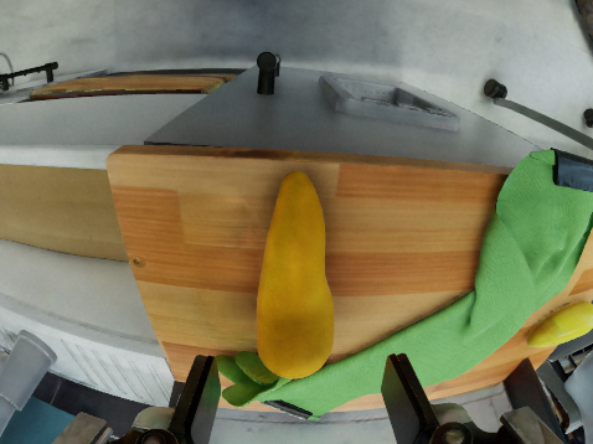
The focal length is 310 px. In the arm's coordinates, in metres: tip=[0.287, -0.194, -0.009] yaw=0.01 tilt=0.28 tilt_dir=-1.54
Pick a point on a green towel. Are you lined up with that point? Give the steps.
Green towel: at (550, 251)
Spot straight below the gripper: (300, 329)
Offset right in the picture ≈ 0.154 m
Offset up in the picture ≈ 0.010 m
Picture right, in the arm's axes = (cos(yaw), sin(yaw)) = (cos(0.01), sin(0.01)) = (1.000, 0.010)
Picture up, in the arm's axes = (-sin(yaw), cos(yaw)) = (-0.010, 1.000)
Move = offset right × picture right + offset up × picture up = 0.154 × (1.000, 0.010) + 0.010 × (-0.010, 1.000) = (0.154, 0.012) m
New position = tip + move = (0.287, -0.194) + (0.154, 0.012) = (0.441, -0.182) m
Length of the move = √(0.154² + 0.012²) = 0.154 m
Lined up (within 0.02 m)? 0.154 ≥ 0.02, so no
